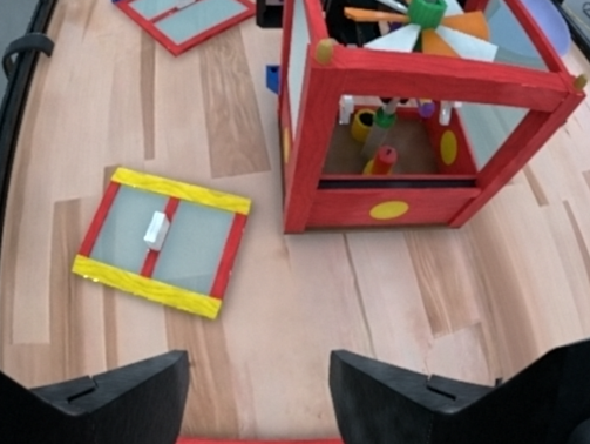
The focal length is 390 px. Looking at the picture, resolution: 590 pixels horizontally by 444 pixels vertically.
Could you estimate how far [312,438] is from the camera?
0.222 metres

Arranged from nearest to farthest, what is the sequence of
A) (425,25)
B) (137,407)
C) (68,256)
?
1. (137,407)
2. (425,25)
3. (68,256)

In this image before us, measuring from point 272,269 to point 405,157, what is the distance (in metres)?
0.140

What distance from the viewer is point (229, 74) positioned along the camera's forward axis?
0.337 meters

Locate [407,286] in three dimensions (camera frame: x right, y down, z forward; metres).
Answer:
(0.081, 0.046, 0.270)

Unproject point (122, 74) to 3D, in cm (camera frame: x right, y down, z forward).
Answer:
(-16.5, -14.1, 32.9)

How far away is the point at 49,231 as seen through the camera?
25.8cm

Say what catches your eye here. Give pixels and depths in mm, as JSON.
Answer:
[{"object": "door", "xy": [215, 8], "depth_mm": 373}, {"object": "fan", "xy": [419, 25], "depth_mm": 175}, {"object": "pane", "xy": [180, 256], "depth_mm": 259}]

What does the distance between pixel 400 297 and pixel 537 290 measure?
5.00 inches

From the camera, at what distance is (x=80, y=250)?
249 millimetres

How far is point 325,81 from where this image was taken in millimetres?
138

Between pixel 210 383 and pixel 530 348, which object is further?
pixel 530 348

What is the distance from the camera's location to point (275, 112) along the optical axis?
0.323m

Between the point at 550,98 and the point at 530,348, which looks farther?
the point at 530,348

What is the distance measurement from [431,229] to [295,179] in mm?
136

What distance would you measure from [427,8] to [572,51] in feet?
1.501

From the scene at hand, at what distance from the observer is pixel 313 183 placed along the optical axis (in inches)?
8.26

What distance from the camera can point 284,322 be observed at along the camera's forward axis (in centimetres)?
25.2
